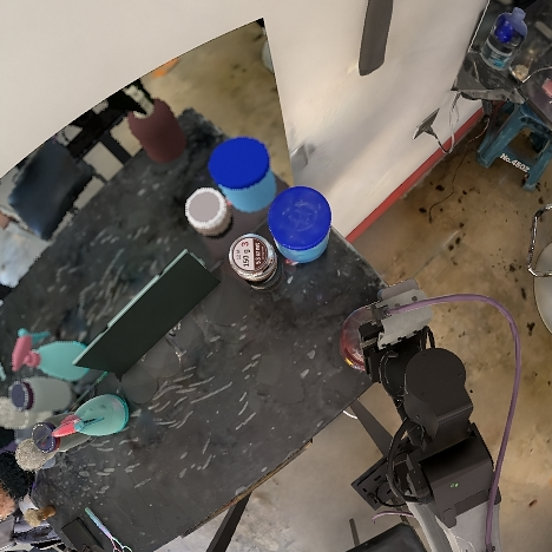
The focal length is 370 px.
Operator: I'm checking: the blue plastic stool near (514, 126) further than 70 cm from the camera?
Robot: yes
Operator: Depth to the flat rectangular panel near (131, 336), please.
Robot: 65.3 cm
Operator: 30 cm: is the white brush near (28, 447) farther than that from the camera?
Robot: yes
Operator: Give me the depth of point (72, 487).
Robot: 68.8 cm
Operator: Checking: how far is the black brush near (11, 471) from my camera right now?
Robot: 54.3 cm
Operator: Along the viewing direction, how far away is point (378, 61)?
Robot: 52.3 cm
